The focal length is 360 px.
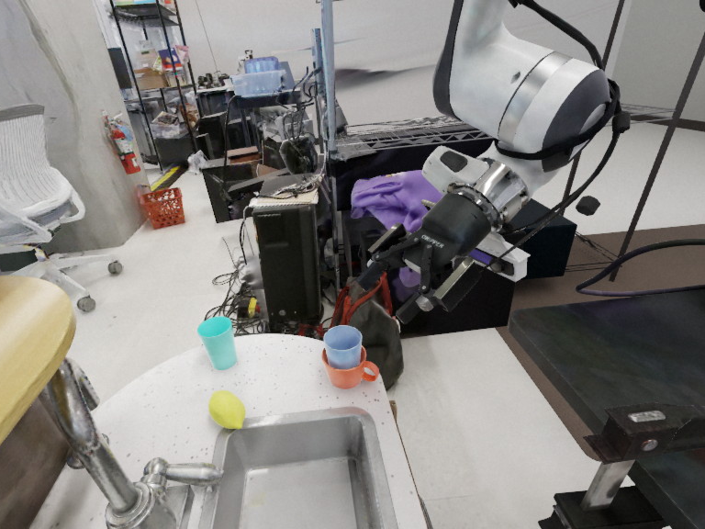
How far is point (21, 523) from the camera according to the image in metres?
0.315

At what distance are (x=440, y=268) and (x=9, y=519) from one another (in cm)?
50.5

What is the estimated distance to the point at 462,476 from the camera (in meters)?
0.941

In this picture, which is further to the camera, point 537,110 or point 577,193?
point 577,193

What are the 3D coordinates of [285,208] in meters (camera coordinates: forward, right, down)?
(1.189, -0.234, -0.191)

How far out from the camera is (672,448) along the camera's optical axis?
225 mm

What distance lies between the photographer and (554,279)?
171.7 cm

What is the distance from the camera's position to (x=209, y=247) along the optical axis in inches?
86.76

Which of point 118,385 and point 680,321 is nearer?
point 680,321

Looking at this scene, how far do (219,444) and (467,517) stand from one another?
72.2cm

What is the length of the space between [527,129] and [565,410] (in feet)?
3.322

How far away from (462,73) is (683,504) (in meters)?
0.395

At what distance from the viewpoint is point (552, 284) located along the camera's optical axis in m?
1.685

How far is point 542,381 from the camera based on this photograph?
1.203m

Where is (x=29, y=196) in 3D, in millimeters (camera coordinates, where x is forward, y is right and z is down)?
(1455, -1445, -306)

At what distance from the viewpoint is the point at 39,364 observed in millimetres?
177

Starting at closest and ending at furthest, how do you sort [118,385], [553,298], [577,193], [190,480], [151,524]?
[151,524], [190,480], [577,193], [118,385], [553,298]
